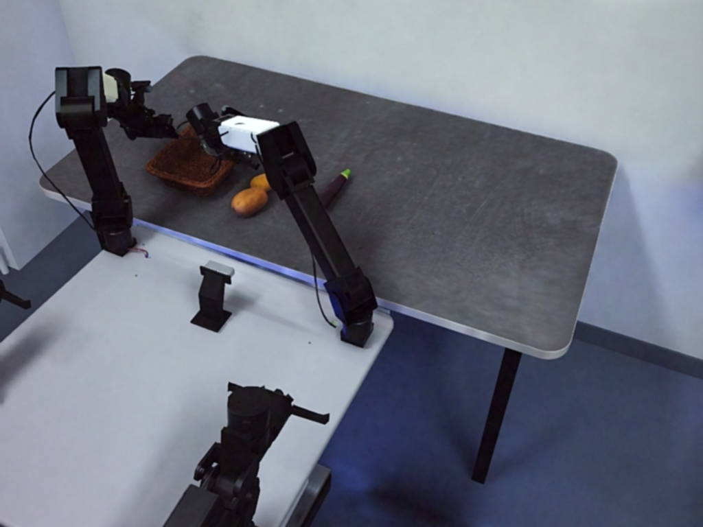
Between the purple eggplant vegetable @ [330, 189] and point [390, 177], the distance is 19cm.
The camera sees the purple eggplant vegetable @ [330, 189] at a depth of 175cm.
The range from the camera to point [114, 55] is 249cm.
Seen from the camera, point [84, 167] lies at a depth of 144cm.
